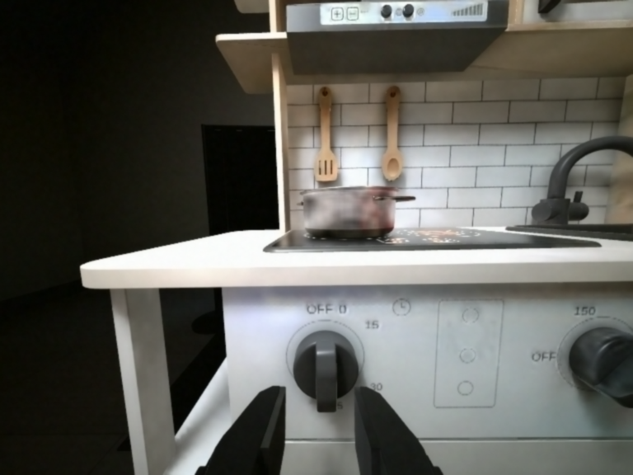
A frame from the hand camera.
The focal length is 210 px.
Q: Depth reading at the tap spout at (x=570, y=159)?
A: 334 millimeters
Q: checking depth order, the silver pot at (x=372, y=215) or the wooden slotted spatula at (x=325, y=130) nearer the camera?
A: The silver pot
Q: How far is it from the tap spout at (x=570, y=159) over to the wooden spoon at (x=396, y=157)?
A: 276 millimeters
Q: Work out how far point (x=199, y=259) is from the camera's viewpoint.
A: 145 millimeters
